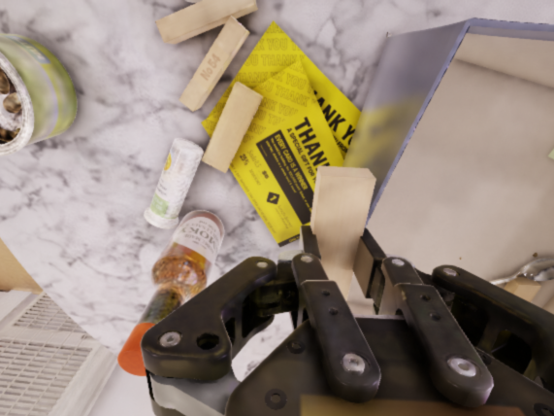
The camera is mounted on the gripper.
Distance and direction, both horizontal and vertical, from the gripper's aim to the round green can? Translate 21.9 cm left and 8.7 cm up.
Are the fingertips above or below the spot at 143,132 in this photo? In the photo, the fingertips are below the spot at 143,132.
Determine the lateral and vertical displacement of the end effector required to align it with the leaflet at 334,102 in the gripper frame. The in-plane displacement from the gripper axis to the leaflet at 334,102 amounts to 2.0 cm right and 7.0 cm up.
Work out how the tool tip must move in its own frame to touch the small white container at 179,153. The fingertips will meet the small white container at 179,153 after a gripper-frame move of 11.8 cm left, 2.9 cm up and 12.4 cm forward.
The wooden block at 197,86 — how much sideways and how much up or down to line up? 9.7 cm left and 8.2 cm up, then it's aligned.
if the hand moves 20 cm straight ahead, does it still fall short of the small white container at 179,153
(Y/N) N.
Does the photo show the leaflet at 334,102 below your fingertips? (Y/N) N.
